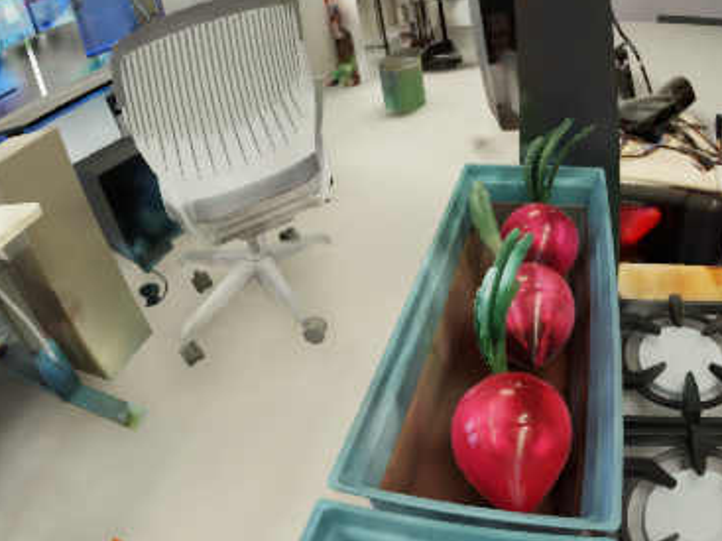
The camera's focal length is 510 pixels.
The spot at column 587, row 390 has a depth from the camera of 21.1 centimetres.
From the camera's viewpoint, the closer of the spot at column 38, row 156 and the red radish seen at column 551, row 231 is the red radish seen at column 551, row 231.
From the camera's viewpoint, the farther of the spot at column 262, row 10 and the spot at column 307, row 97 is the spot at column 307, row 97.
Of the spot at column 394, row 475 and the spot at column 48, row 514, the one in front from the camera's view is the spot at column 394, row 475.
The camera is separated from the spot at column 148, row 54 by 89.9 centimetres.
